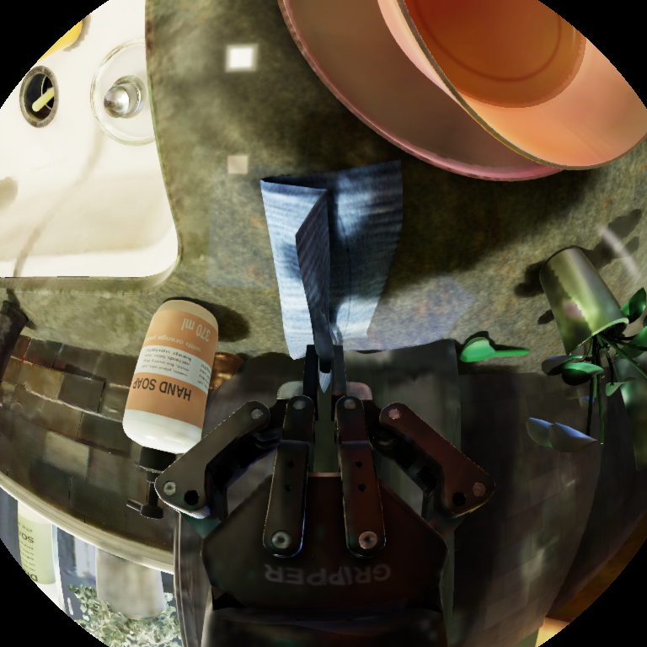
**Question:** Along the viewing direction, how far away is the green leafy plant at (583, 298)? Reply in plain English.
**Answer:** It's about 5.1 inches away.

**Question:** Along the viewing direction, how far away is the spot at pixel (303, 470)? Reply in plain English.
**Answer:** It's about 3.2 inches away.

**Question:** Along the viewing direction, how far away is the blue cloth at (322, 242)? Reply in plain English.
**Answer:** It's about 4.9 inches away.

**Question:** Along the viewing direction, how far away is the green utensil at (478, 346)? Reply in plain English.
**Answer:** It's about 10.8 inches away.

**Question:** Along the viewing direction, how far away is the hand soap bottle at (173, 332)? Reply in plain English.
**Answer:** It's about 7.5 inches away.

